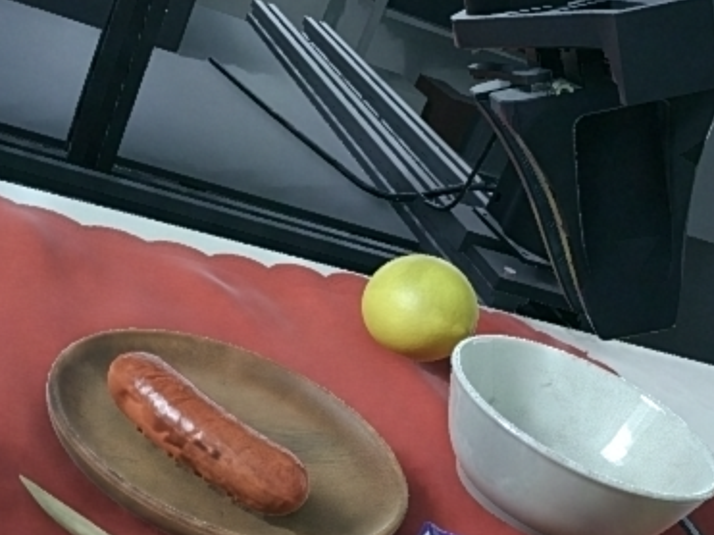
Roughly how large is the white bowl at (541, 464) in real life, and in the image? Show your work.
Real size ≈ 10.9 cm
Edges: (450, 394), (688, 513)
Apparent size = √((688 - 450)² + (513 - 394)²) = 266 px
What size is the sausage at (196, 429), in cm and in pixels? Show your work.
Real size ≈ 9.2 cm
Edges: (109, 367), (302, 505)
Apparent size = √((302 - 109)² + (505 - 367)²) = 237 px
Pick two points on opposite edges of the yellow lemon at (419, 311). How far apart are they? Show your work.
Real size ≈ 5.4 cm
Edges: (398, 353), (444, 262)
Apparent size = √((444 - 398)² + (353 - 262)²) = 102 px
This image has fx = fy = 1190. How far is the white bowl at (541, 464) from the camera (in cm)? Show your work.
Distance from the camera = focal length × real size / apparent size = 1190 × 10.9 / 266 = 48.8 cm
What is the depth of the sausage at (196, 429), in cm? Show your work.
Distance from the camera = focal length × real size / apparent size = 1190 × 9.2 / 237 = 46.2 cm
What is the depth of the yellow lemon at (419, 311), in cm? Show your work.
Distance from the camera = focal length × real size / apparent size = 1190 × 5.4 / 102 = 63.0 cm
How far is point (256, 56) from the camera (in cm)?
129.8
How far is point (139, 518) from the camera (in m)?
0.419
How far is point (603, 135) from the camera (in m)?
0.307
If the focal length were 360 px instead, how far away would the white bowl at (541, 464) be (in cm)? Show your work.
Distance from the camera = focal length × real size / apparent size = 360 × 10.9 / 266 = 14.8 cm
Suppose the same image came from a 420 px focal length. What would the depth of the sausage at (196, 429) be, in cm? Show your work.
Distance from the camera = focal length × real size / apparent size = 420 × 9.2 / 237 = 16.3 cm
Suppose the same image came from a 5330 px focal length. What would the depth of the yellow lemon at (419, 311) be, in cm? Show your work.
Distance from the camera = focal length × real size / apparent size = 5330 × 5.4 / 102 = 282.2 cm
